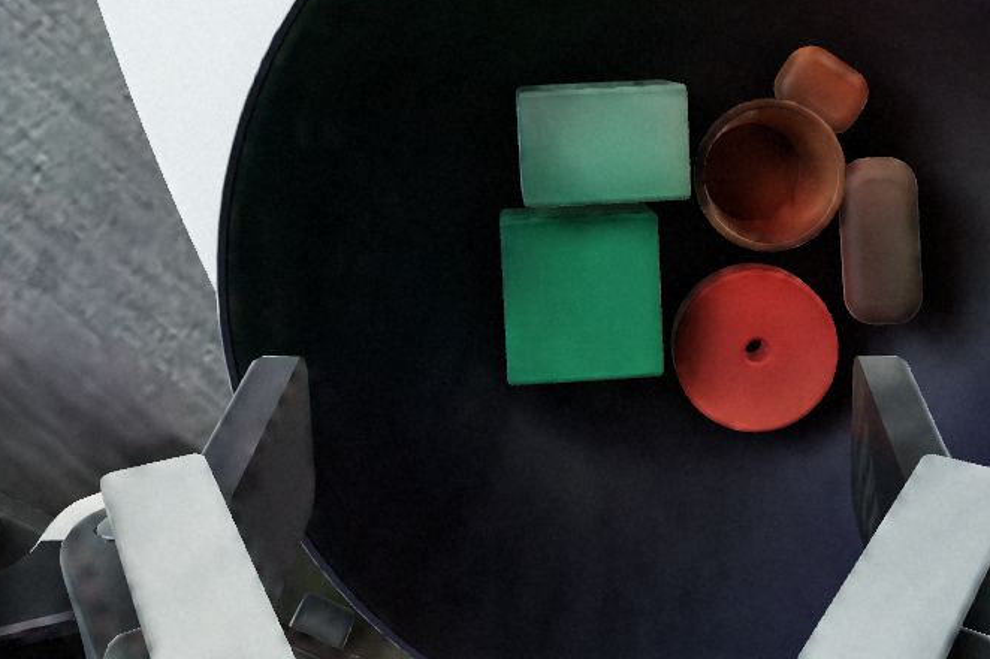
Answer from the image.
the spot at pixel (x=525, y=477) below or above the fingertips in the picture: below
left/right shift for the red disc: 4 centimetres right
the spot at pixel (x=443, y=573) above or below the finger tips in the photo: below
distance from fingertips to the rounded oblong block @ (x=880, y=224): 11 centimetres
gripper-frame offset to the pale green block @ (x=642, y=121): 1 centimetre right / 1 centimetre up / 9 centimetres forward
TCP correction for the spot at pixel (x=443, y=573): 3 centimetres left / 7 centimetres down
